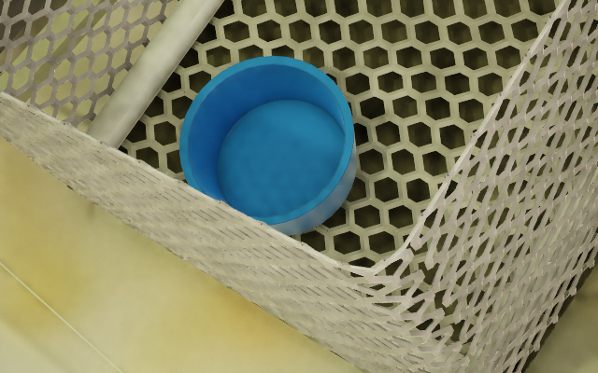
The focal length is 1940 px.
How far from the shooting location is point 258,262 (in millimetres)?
1028

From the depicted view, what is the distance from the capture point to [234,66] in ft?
4.160

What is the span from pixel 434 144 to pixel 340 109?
0.077 m

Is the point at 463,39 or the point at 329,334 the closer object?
the point at 329,334

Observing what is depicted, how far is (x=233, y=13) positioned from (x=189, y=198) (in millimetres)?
460

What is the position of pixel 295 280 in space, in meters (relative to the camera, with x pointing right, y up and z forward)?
(-0.002, -0.049, 1.008)

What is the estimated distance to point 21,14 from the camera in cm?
118.6

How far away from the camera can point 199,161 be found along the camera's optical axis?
1.274 meters

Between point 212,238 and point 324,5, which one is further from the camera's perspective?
point 324,5

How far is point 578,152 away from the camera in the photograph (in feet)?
3.503

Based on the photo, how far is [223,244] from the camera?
1.035 meters

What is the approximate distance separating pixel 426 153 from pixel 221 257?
0.221 metres

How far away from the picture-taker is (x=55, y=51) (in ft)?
4.530

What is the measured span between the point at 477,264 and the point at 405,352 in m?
0.077

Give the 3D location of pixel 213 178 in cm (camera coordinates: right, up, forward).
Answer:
(-5.7, 0.5, 129.2)

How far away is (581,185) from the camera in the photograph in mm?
1231

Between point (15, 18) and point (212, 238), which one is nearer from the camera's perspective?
point (212, 238)
